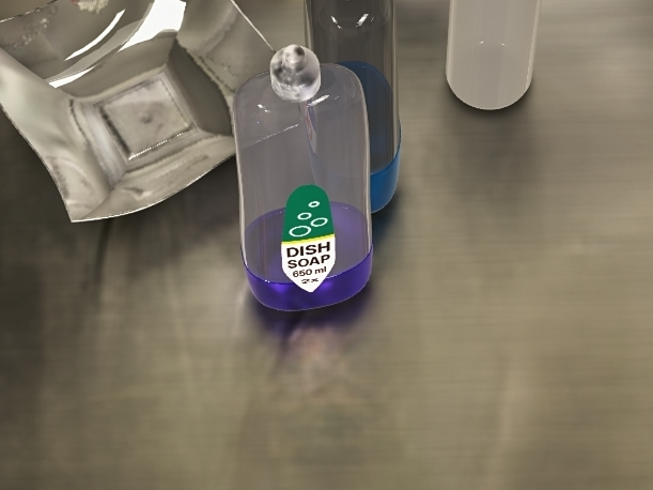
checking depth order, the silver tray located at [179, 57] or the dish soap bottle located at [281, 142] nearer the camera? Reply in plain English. Of the silver tray located at [179, 57] and the dish soap bottle located at [281, 142], the camera is closer to the dish soap bottle.
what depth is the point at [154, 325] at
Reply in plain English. The camera is separated from the point at [154, 325] by 1.48 m.
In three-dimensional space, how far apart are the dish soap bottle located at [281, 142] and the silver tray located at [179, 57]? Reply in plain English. As the crow flies, the dish soap bottle located at [281, 142] to the silver tray located at [179, 57] is 0.30 m.
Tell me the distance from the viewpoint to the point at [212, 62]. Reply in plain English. The point at [212, 62] lies at roughly 1.56 m from the camera.
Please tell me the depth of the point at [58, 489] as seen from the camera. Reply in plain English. In this image, the depth of the point at [58, 489] is roughly 1.43 m.
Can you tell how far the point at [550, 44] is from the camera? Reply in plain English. The point at [550, 44] has a depth from the camera of 1.58 m.
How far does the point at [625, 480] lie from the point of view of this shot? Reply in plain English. The z-distance from the camera to the point at [625, 480] is 1.43 m.
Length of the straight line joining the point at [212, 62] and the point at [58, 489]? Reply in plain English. The distance from the point at [212, 62] to the point at [58, 489] is 0.32 m.
